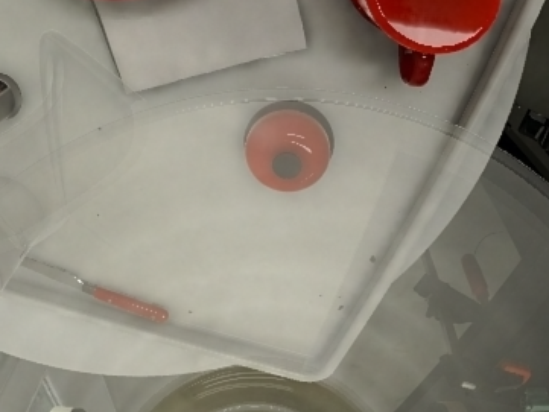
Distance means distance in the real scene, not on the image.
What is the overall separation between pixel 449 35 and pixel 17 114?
0.35 meters

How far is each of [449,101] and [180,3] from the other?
211mm

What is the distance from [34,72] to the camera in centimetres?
34.3

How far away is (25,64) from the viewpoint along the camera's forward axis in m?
0.34

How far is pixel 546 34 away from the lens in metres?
0.95

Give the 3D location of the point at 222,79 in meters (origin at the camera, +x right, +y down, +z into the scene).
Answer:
(-0.038, -0.097, 0.345)

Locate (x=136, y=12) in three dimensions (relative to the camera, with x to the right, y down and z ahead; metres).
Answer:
(-0.097, -0.146, 0.313)

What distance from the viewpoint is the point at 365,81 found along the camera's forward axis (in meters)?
0.34

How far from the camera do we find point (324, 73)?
0.34m

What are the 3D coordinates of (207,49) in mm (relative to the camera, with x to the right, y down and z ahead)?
(-47, -116, 328)

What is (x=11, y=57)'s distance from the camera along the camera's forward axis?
0.34 meters

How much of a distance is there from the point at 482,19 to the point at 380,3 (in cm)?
5.9

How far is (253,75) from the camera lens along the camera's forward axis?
342 millimetres

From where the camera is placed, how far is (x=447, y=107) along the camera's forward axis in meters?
0.34

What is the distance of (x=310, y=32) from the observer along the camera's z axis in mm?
322
